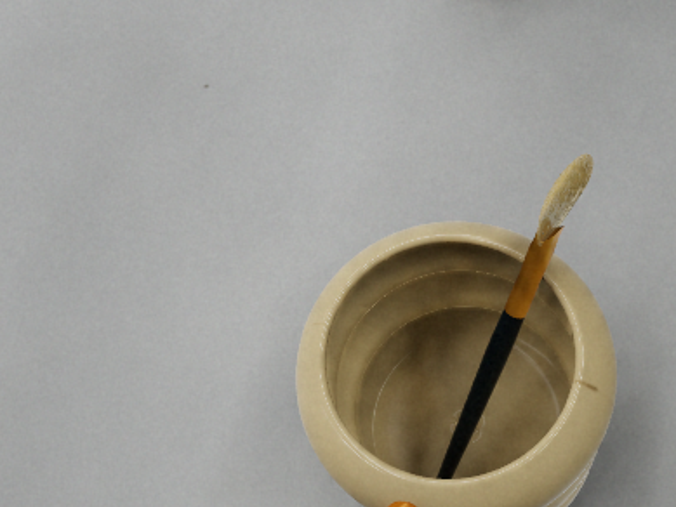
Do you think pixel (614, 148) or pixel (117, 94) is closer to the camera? Pixel (614, 148)
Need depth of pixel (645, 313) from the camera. About 34.3 centimetres
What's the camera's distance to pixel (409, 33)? About 43.7 centimetres
